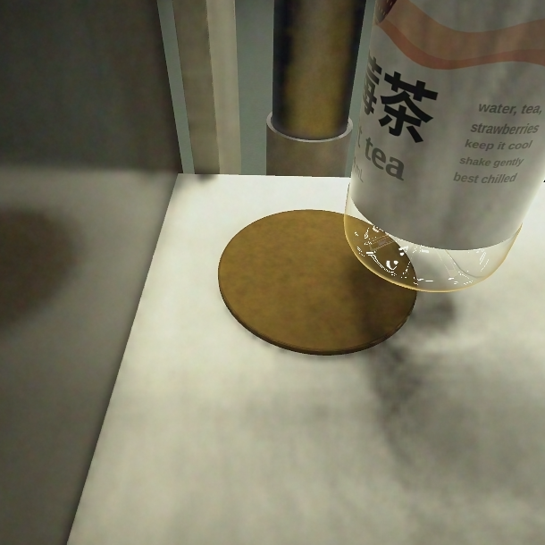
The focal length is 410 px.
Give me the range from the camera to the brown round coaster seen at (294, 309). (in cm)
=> That's 17.0 cm.
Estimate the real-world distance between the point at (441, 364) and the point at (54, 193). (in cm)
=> They're about 14.1 cm apart.
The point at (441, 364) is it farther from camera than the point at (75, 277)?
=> Yes
